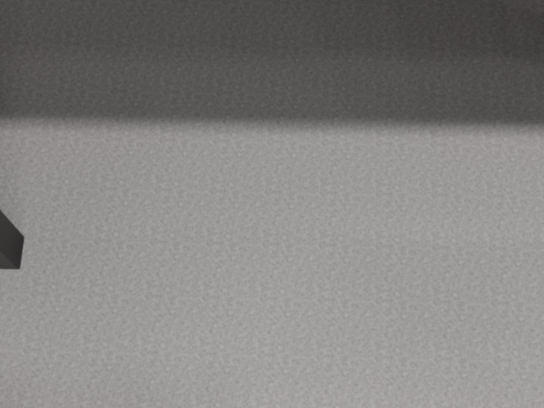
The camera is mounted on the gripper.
What's the camera depth reading for the point at (367, 187)? Answer in a sentence.
Answer: The camera sees the point at (367, 187) at a depth of 110.1cm.
What's the depth to the point at (266, 333)? Answer in a sentence.
Answer: Looking through the camera, the point at (266, 333) is about 104.3cm away.
If I'm looking through this camera, how far away is the point at (63, 256)? Answer in a sentence.
Answer: Seen from the camera, the point at (63, 256) lies at a depth of 109.0cm.
Report the depth value at the point at (183, 215). Answer in a sentence.
Answer: Along the camera's viewing axis, the point at (183, 215) is 110.0cm out.
How much distance separates the camera from the point at (270, 225)? Answer in a sentence.
Answer: The photo places the point at (270, 225) at a depth of 109.0cm.
